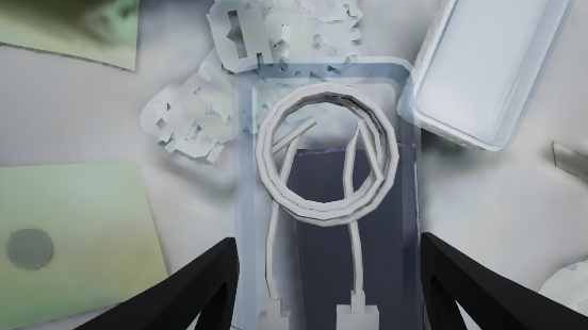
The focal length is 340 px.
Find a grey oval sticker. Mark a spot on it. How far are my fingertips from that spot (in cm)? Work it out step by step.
Where the fingertips would meet: at (329, 249), depth ≈ 11.8 cm
Grey oval sticker: at (25, 249), depth ≈ 19.3 cm
Ahead = object depth - fingertip depth = 19.3 - 11.8 = 7.5 cm
Right of the fingertips ≈ -17.3 cm
Down from the fingertips ≈ 1.8 cm
Total distance = √(ahead² + right² + down²) = √(7.5² + (-17.3)² + 1.8²) = 18.9 cm
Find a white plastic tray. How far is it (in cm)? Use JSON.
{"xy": [493, 78], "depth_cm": 20.1}
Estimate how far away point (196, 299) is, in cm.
8.1
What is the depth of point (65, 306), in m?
0.20
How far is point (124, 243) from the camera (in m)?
0.20
